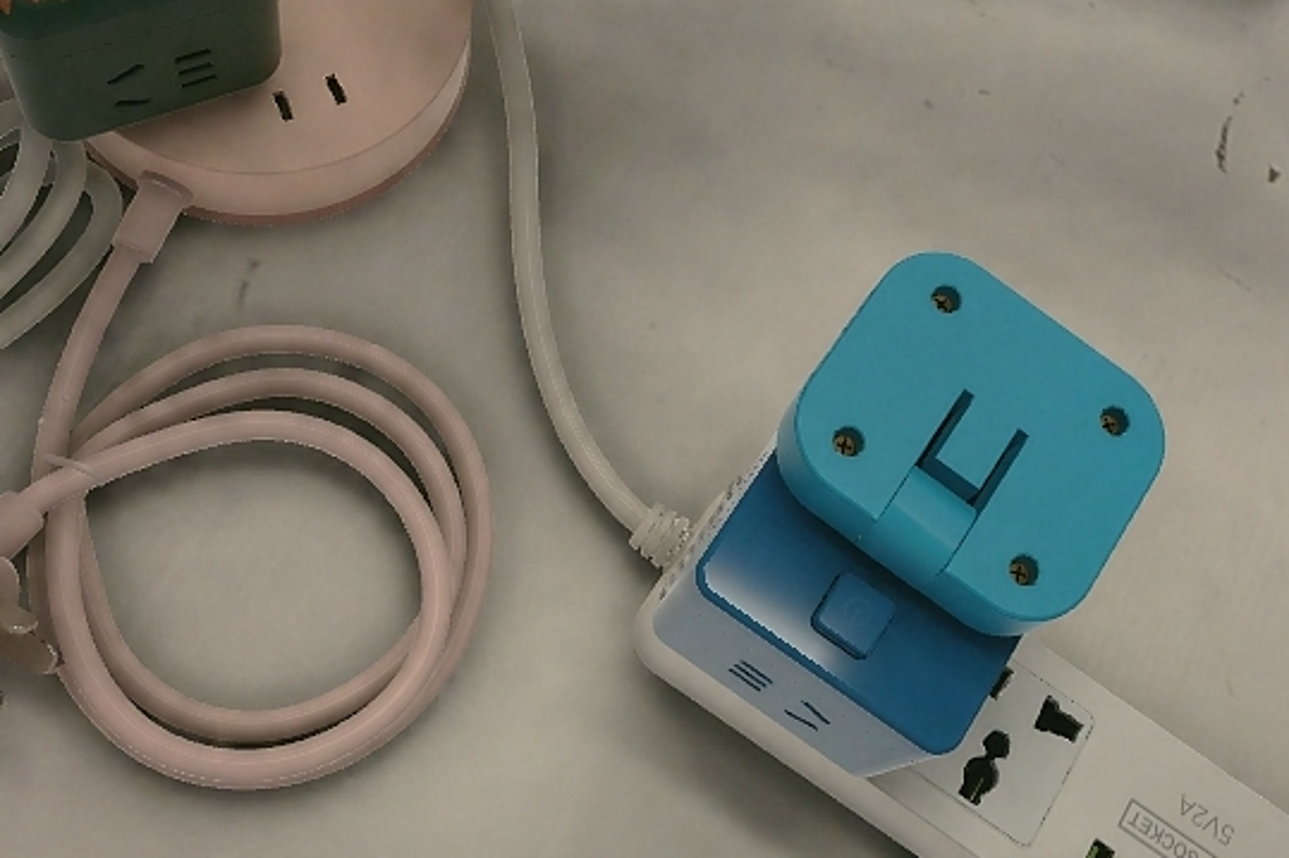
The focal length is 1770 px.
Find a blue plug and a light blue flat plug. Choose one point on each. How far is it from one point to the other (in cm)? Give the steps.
Blue plug: pixel (809, 663), depth ≈ 32.9 cm
Light blue flat plug: pixel (962, 376), depth ≈ 33.6 cm
Difference in the image plane ≈ 6.0 cm
Depth difference = 33.6 − 32.9 = 0.7 cm
Total distance = √(difference in the image plane² + depth difference²) = √(6.0² + 0.7²) = 6.0 cm
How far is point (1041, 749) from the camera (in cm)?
39.4
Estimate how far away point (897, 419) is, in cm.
33.0
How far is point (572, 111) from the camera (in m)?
0.46
